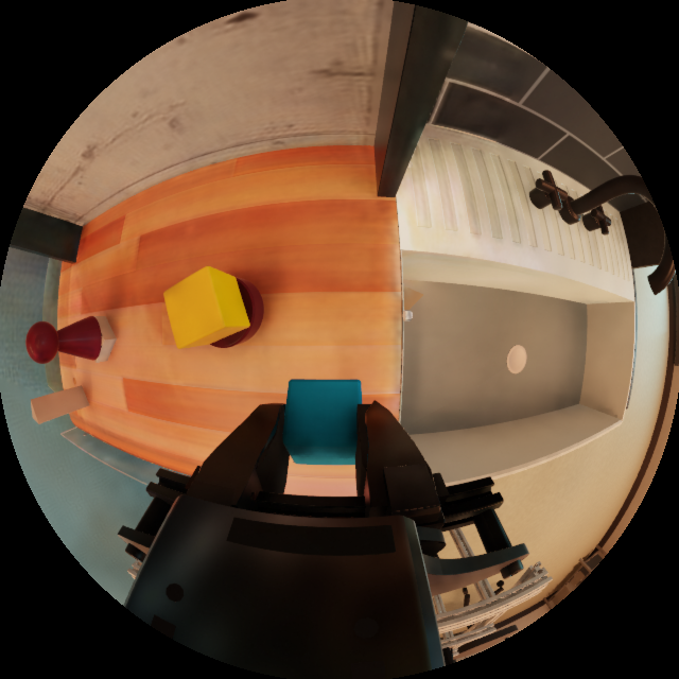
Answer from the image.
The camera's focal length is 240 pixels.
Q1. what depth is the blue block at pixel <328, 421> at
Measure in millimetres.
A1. 80 millimetres

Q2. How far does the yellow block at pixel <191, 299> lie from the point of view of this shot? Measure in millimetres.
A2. 89 millimetres

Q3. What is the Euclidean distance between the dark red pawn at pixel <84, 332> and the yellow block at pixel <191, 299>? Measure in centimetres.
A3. 13.8 centimetres

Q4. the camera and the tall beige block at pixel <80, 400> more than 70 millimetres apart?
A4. Yes

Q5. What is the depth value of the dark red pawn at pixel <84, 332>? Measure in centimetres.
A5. 10.8 centimetres

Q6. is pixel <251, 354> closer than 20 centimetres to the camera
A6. Yes

